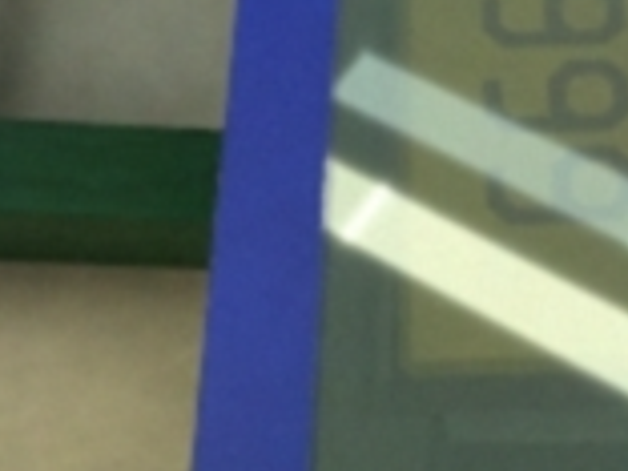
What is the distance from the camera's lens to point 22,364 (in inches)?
6.92

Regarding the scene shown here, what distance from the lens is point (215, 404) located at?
0.092 m

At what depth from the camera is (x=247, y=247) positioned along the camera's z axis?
3.80 inches

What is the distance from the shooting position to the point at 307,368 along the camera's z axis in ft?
0.304

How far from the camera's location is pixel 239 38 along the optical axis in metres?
0.103

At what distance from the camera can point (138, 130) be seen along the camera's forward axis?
16.6 centimetres
